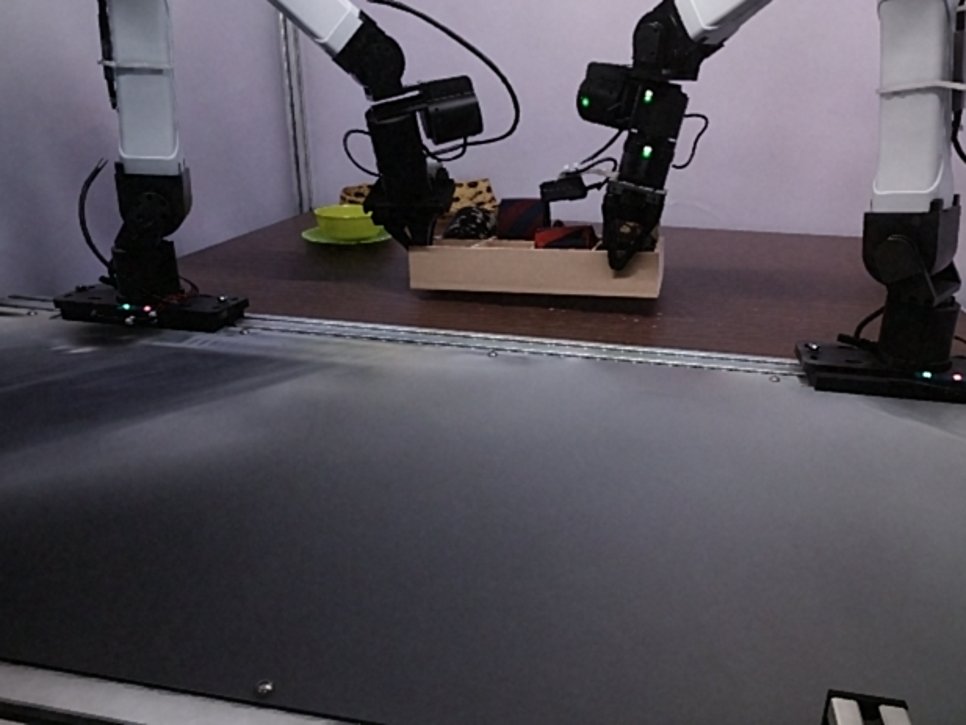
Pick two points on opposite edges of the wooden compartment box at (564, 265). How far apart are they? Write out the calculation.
Real span ≈ 31.4 cm
Edges: (408, 262), (663, 267)
Span in pixels = √((663 − 408)² + (267 − 262)²) = 255 px
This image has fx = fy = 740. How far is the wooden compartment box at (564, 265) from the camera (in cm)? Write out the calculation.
Depth = focal length × real span / span in pixels = 740 × 31.4 / 255 = 91.1 cm
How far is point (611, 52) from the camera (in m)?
1.395
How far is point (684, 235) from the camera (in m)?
1.360
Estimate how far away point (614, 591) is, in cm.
41.0
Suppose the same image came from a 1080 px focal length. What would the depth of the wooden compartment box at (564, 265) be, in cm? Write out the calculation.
Depth = focal length × real span / span in pixels = 1080 × 31.4 / 255 = 133.0 cm
